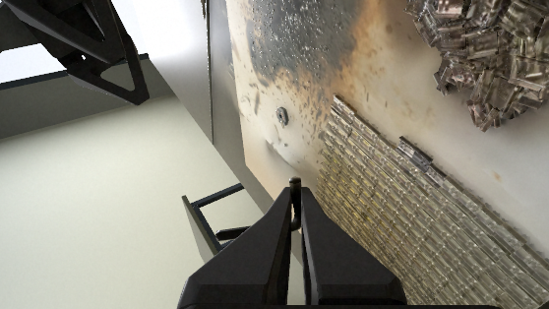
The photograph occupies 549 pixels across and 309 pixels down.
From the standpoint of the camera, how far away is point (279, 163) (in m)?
0.480

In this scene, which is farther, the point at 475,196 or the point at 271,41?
the point at 271,41

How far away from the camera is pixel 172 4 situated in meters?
0.763

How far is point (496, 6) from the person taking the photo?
15.6cm

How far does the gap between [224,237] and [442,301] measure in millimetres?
219

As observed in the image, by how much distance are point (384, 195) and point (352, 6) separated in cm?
15.7

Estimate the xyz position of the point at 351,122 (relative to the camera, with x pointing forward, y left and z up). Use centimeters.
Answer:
(29.3, -7.0, 2.8)

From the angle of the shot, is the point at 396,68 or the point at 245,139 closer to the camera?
the point at 396,68

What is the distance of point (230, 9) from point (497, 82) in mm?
358

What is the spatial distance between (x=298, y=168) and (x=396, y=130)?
193 millimetres

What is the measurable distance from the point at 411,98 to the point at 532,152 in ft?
0.273

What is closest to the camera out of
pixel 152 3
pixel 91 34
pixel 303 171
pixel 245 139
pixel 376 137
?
pixel 376 137

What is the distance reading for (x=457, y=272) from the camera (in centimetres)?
23.9

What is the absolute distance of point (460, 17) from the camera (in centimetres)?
17.5

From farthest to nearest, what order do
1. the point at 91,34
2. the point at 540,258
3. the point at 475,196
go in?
the point at 91,34, the point at 475,196, the point at 540,258

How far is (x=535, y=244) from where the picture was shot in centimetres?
18.1

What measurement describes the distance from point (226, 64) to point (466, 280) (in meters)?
0.500

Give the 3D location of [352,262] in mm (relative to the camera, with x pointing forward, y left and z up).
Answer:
(79, -20, -27)

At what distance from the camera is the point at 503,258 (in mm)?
201

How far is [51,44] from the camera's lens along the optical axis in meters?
0.305

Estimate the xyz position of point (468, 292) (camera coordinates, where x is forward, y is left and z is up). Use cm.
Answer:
(23.7, -15.0, -10.6)

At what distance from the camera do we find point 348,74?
0.280m

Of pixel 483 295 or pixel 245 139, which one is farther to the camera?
pixel 245 139
